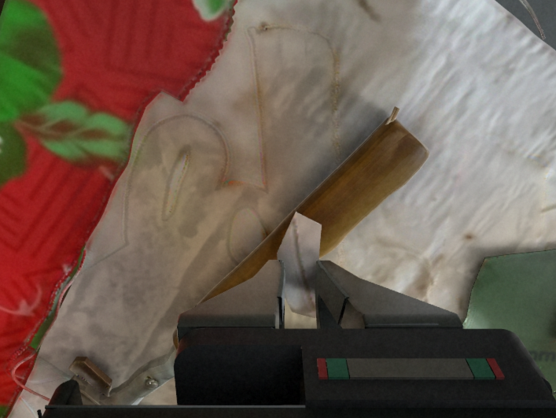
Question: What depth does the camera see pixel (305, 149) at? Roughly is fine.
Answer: Around 0.24 m.

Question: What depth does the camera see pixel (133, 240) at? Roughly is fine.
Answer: Around 0.26 m.

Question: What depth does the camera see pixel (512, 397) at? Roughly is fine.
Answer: Around 0.09 m.

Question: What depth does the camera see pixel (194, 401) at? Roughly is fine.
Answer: Around 0.11 m.

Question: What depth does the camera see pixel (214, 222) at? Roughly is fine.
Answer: Around 0.25 m.

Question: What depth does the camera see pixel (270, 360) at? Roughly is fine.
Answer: Around 0.11 m.

